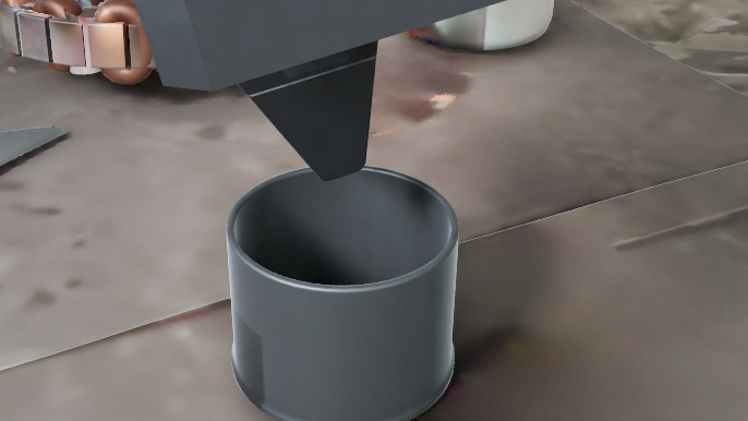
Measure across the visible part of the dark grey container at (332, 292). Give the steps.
Actual size ≈ 5.5 cm
Endpoints: (230, 292), (454, 292)
Size in the image = 454 − 230 = 224 px
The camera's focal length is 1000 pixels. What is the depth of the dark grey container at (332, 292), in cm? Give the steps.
Distance from the camera = focal length × actual size / size in the image = 1000 × 5.5 / 224 = 24.6 cm
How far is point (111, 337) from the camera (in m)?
0.280
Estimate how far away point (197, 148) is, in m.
0.378
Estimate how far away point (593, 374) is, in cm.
26.4
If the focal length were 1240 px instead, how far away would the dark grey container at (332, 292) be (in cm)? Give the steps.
Distance from the camera = focal length × actual size / size in the image = 1240 × 5.5 / 224 = 30.4 cm
